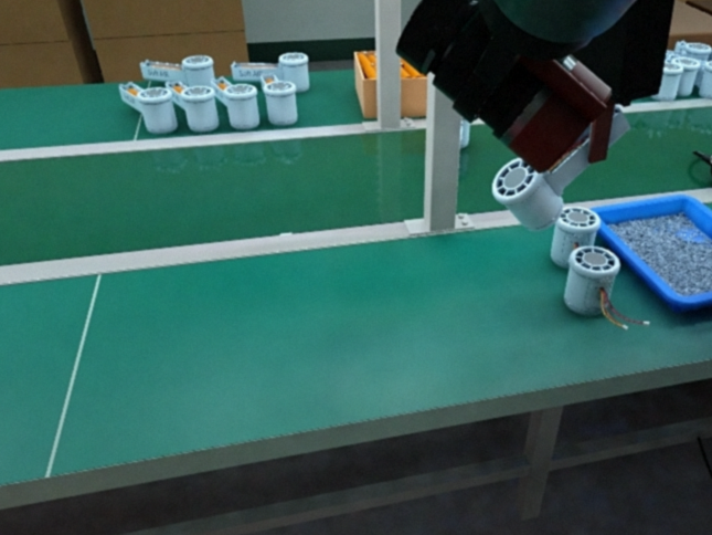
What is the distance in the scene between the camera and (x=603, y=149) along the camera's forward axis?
61.6 cm

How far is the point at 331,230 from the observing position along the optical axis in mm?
872

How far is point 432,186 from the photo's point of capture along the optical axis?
2.676 feet

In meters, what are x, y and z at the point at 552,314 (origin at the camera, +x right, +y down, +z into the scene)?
(0.227, 0.054, 0.710)

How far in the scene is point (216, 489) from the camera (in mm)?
1432

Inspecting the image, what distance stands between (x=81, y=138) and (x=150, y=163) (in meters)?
0.165

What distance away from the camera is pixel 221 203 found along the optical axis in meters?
0.945

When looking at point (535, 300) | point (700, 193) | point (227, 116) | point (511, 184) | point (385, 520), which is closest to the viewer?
point (511, 184)

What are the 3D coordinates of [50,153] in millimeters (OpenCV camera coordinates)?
(-485, -182, 1090)

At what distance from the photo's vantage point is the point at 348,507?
118.3 centimetres

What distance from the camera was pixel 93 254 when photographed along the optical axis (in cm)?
84.8

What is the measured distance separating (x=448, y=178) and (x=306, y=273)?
218 mm

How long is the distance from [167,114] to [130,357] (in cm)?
57.1

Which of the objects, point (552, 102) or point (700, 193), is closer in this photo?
point (552, 102)

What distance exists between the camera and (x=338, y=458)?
1478mm

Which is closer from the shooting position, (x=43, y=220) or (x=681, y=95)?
(x=43, y=220)

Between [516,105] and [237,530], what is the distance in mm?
1035
